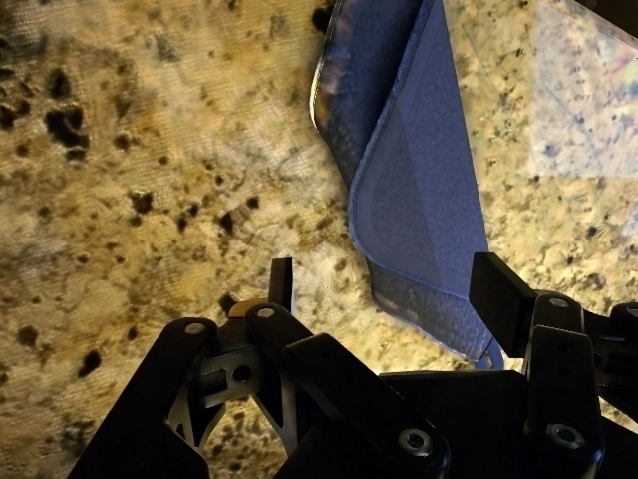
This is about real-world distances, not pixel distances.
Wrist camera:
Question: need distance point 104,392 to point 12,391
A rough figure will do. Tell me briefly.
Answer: That's roughly 0.05 m.

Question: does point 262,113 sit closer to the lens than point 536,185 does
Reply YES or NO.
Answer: YES

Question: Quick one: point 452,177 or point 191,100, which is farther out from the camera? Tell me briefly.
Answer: It would be point 452,177.

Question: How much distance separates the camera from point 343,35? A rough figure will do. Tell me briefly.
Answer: That's 0.23 m.

